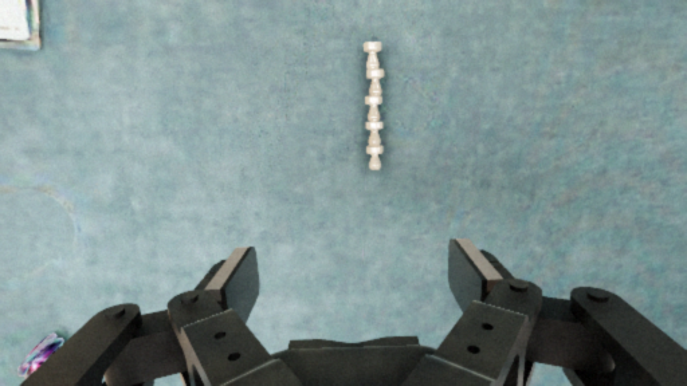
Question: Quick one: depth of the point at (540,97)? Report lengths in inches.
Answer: 9.7 inches from the camera.

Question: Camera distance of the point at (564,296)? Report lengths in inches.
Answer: 11.2 inches.

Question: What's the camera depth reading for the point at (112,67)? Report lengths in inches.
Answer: The depth is 9.8 inches.

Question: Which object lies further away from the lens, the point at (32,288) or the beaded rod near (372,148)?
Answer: I think the point at (32,288).

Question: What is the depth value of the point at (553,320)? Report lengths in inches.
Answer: The depth is 3.8 inches.

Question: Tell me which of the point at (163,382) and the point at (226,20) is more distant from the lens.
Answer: The farther one is the point at (163,382).

